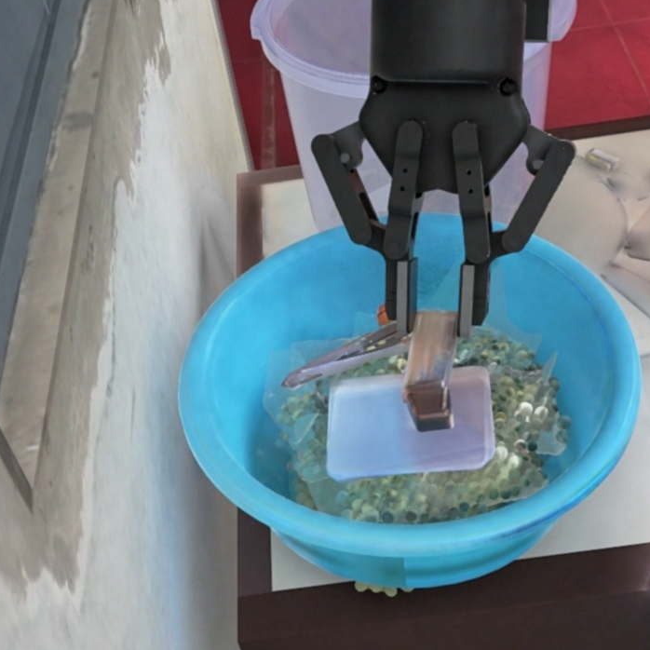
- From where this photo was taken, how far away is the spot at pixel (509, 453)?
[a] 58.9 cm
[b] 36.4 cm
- a
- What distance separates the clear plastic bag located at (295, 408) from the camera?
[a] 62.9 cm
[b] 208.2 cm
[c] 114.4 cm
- a
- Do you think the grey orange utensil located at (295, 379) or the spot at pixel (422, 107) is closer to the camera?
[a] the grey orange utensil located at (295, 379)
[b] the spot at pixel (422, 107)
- b
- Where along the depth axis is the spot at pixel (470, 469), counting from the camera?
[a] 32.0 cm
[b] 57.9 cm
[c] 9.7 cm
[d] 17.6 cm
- b
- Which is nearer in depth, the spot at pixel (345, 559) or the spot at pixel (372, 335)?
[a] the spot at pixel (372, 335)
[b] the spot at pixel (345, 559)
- b
